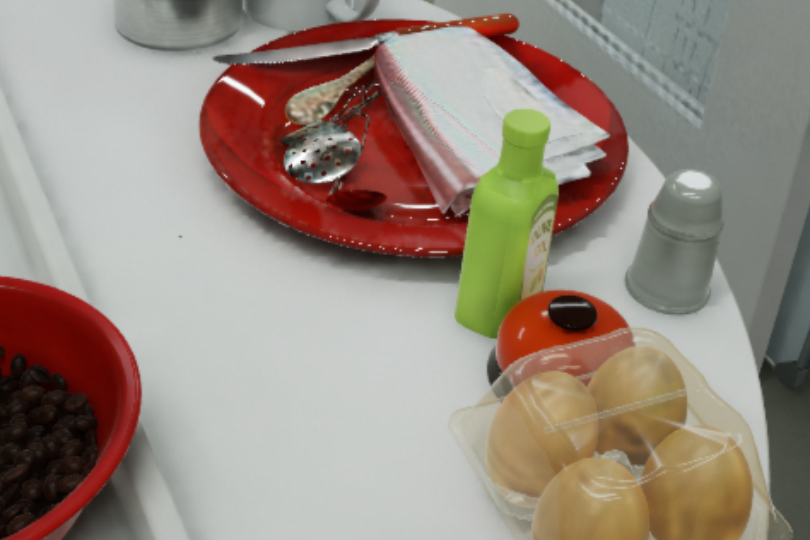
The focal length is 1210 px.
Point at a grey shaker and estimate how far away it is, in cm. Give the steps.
Location: (677, 250)
Edges: (658, 312), (705, 172)
Apparent span = sqrt((705 - 658)^2 + (312 - 172)^2) = 148 px
True span: about 7.8 cm
Depth = focal length * true span / apparent span = 1210 * 7.8 / 148 = 63.8 cm
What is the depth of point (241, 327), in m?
0.600
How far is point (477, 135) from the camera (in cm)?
69.6
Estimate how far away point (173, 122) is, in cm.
75.3
